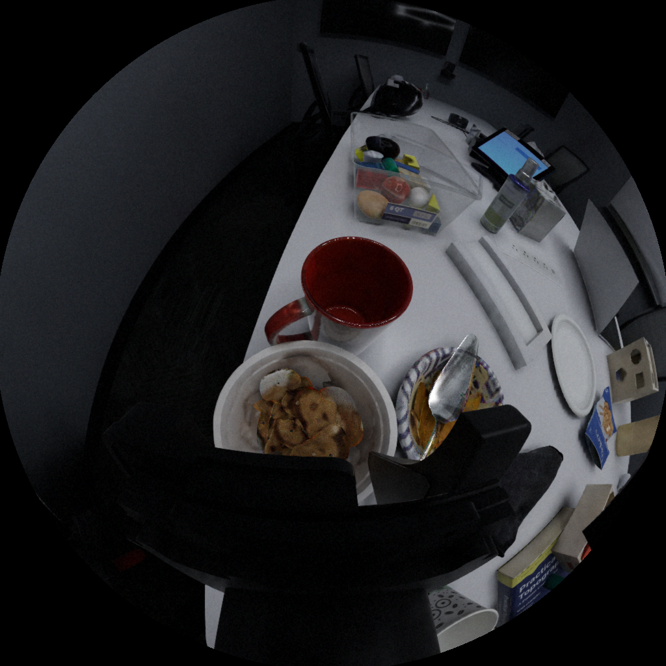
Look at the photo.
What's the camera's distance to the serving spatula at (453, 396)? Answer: 22cm, roughly.
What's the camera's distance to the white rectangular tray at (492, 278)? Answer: 32cm, roughly.
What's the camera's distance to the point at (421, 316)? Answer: 29cm, roughly.
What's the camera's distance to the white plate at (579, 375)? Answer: 28cm, roughly.
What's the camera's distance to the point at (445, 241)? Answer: 36cm, roughly.
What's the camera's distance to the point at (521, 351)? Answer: 26cm, roughly.
